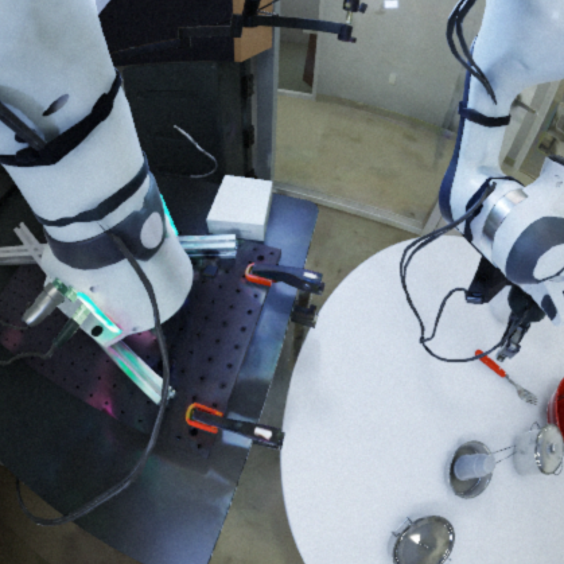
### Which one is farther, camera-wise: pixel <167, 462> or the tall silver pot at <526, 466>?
the tall silver pot at <526, 466>

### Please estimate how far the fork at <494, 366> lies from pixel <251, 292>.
~488 mm

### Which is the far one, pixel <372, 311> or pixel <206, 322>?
pixel <372, 311>

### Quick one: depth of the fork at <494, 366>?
~465 mm

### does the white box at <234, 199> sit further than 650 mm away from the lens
no

